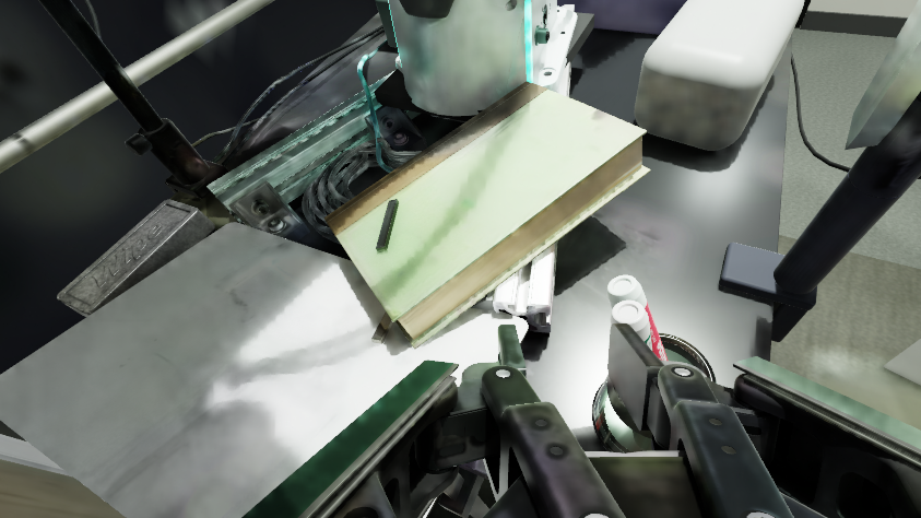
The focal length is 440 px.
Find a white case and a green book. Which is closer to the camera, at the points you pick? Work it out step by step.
White case: at (707, 38), depth ≈ 37.5 cm
Green book: at (438, 233), depth ≈ 30.3 cm
Comparison: 30.3 < 37.5
Answer: green book
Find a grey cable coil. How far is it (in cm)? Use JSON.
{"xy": [331, 172], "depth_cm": 42.4}
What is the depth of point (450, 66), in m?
0.39
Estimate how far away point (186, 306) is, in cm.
32.6
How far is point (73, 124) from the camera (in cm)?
77.4
